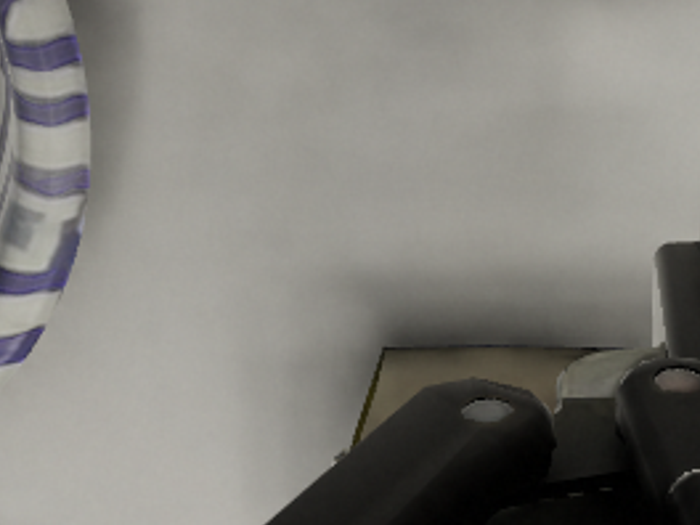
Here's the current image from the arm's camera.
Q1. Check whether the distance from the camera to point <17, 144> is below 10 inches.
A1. yes

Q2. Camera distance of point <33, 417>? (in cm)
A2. ~28.1 centimeters

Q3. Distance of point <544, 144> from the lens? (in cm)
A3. ~24.4 centimeters

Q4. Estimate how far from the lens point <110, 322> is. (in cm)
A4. ~27.0 centimeters

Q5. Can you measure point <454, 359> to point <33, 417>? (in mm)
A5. ~88 millimeters

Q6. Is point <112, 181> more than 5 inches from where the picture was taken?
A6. yes

